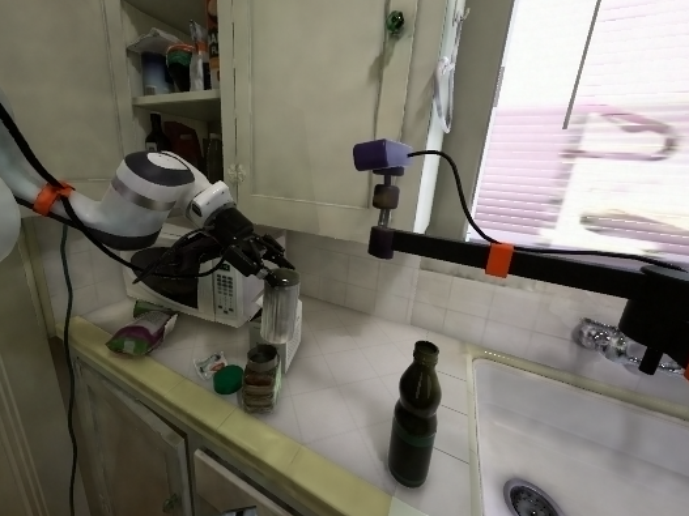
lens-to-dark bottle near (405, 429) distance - 435 mm
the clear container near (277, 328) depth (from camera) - 509 mm
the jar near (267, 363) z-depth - 518 mm
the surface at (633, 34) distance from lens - 567 mm
